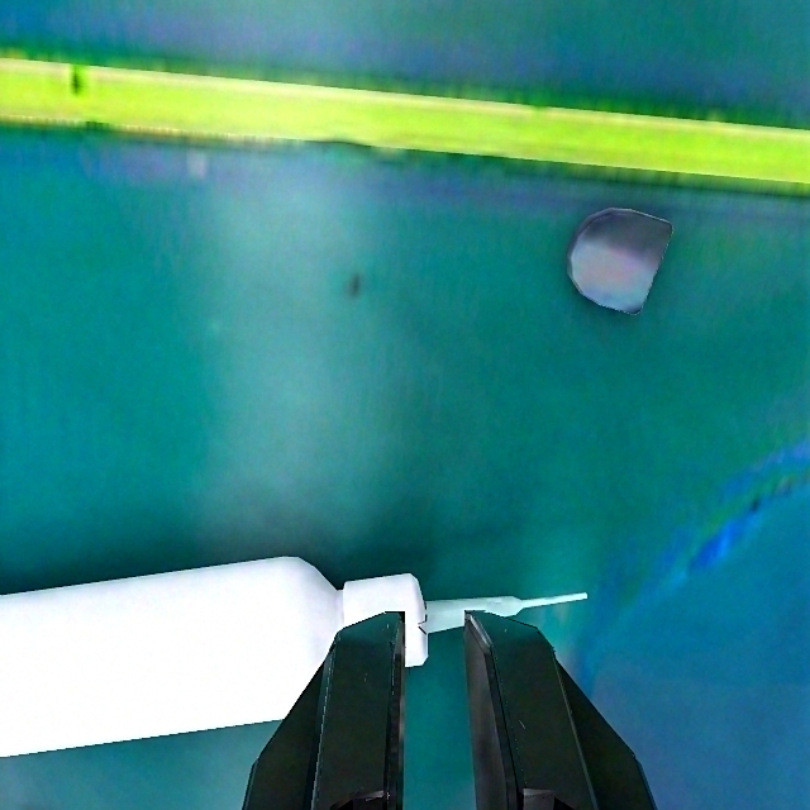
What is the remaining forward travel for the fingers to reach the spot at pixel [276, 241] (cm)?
In the gripper's forward direction, the gap from the tips to the spot at pixel [276, 241] measures 5.2cm.
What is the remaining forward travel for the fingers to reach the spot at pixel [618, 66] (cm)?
In the gripper's forward direction, the gap from the tips to the spot at pixel [618, 66] measures 5.3cm.
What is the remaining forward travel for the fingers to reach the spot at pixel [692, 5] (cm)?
In the gripper's forward direction, the gap from the tips to the spot at pixel [692, 5] measures 5.3cm.
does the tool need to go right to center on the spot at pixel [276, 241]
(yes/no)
No.
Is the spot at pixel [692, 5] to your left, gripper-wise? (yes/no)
No.
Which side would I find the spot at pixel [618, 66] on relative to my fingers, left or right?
Horizontally, the spot at pixel [618, 66] is offset from the gripper to the right.
